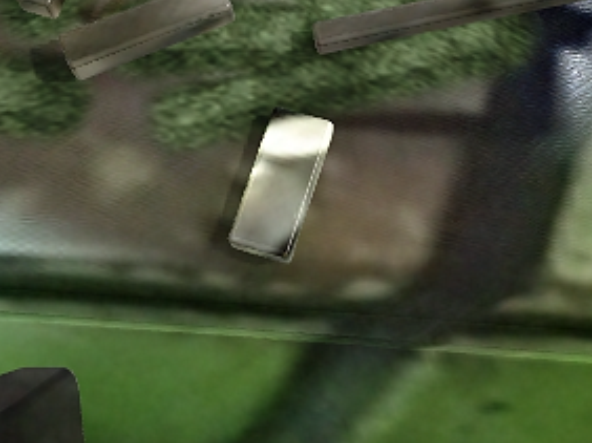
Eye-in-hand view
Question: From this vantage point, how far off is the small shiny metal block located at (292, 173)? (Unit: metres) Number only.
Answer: 0.265

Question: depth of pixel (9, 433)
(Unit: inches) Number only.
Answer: 3.2

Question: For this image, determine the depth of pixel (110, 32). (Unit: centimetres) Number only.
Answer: 27.7

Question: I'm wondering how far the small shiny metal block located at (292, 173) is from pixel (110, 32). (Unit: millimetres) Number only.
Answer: 53

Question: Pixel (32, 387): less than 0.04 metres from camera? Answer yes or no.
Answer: No

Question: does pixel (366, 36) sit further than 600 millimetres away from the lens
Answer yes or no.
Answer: No

